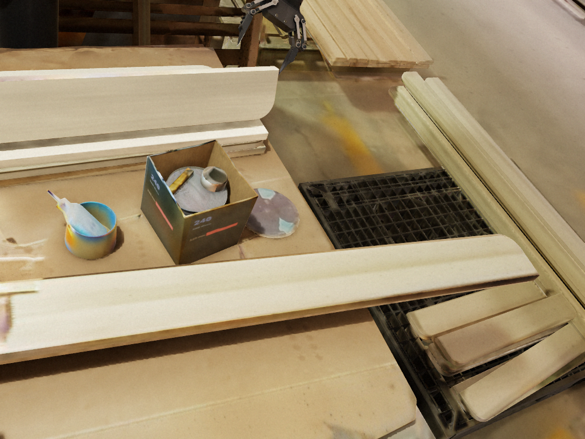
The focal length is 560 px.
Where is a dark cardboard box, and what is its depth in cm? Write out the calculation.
Pixel: (180, 236)
Edge pixels: (167, 151), (228, 247)
Size in pixels = sqrt((228 - 167)^2 + (247 - 151)^2) = 114 px
Real size: about 18.6 cm
Depth = focal length * real size / size in pixels = 560 * 18.6 / 114 = 91.4 cm
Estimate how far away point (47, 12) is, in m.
1.229
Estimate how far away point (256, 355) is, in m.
0.839
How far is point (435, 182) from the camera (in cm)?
233.8
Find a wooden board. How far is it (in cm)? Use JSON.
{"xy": [20, 173], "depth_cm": 88.3}
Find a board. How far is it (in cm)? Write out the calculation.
Pixel: (195, 102)
Edge pixels: (138, 71), (140, 130)
Size in pixels = sqrt((140 - 138)^2 + (130 - 71)^2) = 59 px
Real size: about 9.9 cm
Depth = focal length * real size / size in pixels = 560 * 9.9 / 59 = 94.0 cm
